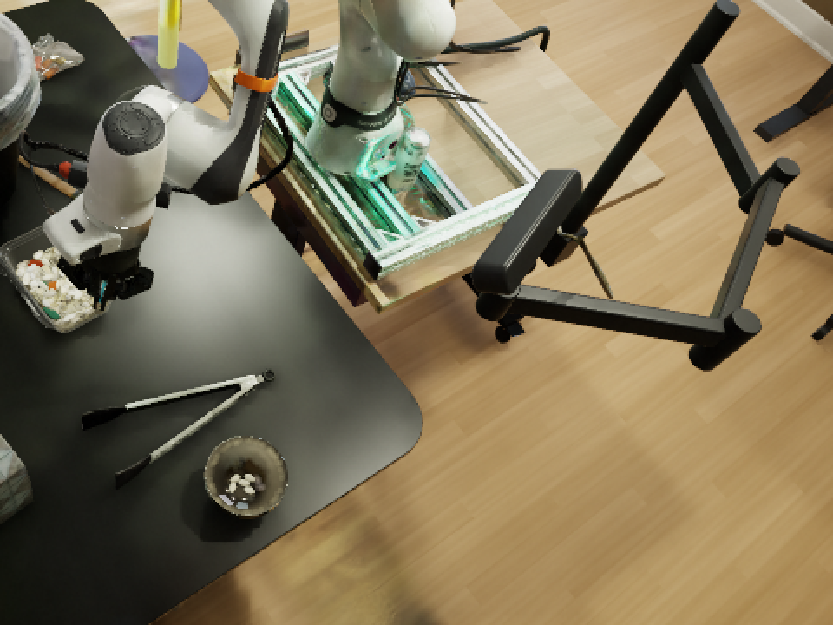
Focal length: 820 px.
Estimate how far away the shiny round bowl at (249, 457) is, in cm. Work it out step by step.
True size: about 12.0 cm
Edge pixels: (246, 436), (246, 519)
Apparent size = 519 - 436 = 83 px
Distance from the camera = focal length * true size / apparent size = 820 * 12.0 / 83 = 118.6 cm
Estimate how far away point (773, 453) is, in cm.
228.1
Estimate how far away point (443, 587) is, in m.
1.92
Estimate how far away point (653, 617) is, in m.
1.97
